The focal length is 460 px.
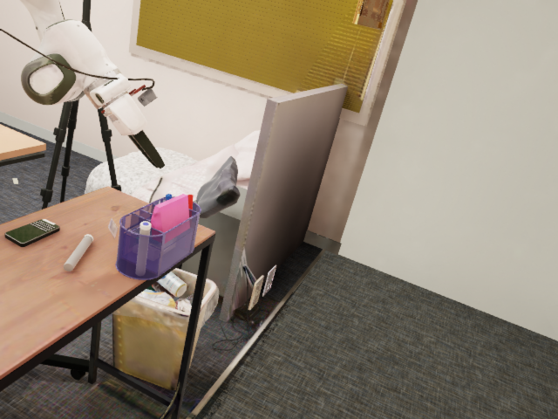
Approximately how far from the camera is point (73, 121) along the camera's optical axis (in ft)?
6.083

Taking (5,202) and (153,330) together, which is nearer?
(153,330)

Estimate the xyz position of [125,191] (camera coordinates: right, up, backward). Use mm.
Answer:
(-795, 93, -2389)

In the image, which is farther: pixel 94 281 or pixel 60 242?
pixel 60 242

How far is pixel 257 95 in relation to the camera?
108.81 inches

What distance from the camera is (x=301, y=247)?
2857 millimetres

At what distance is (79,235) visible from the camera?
1054 millimetres

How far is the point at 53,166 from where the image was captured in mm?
1733

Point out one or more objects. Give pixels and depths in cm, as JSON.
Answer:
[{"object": "white marker", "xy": [76, 254], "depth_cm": 95.0}, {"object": "handheld electronic gadget", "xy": [20, 236], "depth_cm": 97.5}, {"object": "purple desk organizer", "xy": [157, 257], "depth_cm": 94.9}]

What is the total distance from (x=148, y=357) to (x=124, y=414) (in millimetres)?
189

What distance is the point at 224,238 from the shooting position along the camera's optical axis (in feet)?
6.917

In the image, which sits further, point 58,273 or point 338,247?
point 338,247

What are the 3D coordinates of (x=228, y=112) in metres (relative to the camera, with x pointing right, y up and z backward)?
(-0.313, 0.606, -2.867)

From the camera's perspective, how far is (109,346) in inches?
69.42

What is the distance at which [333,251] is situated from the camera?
287.9 centimetres

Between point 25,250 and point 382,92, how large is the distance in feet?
6.609

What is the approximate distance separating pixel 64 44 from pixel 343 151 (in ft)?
6.347

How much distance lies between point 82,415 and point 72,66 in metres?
1.116
